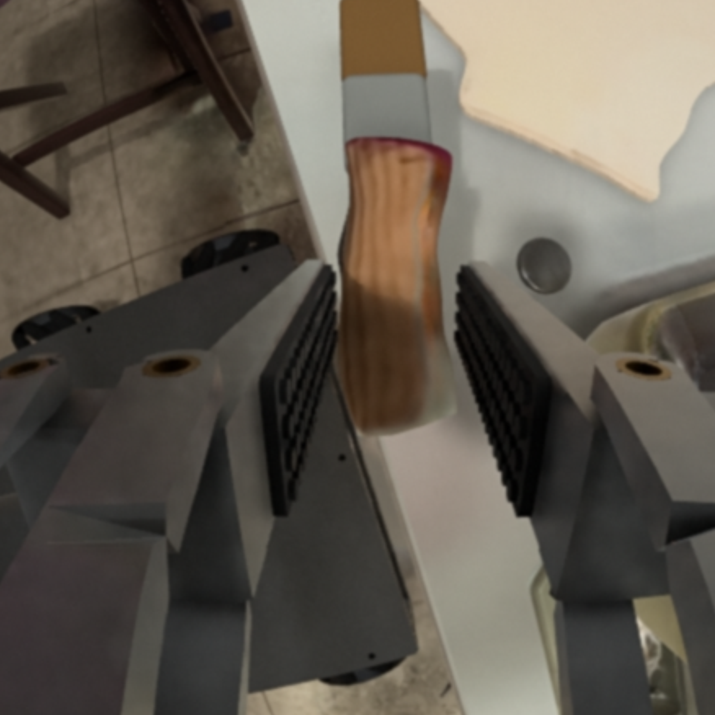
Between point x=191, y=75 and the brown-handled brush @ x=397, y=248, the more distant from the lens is point x=191, y=75.
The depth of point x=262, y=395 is 2.5 inches.
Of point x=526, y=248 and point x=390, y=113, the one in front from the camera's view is point x=390, y=113.
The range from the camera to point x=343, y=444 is 25.9 inches.
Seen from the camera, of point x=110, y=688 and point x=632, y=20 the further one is point x=632, y=20.
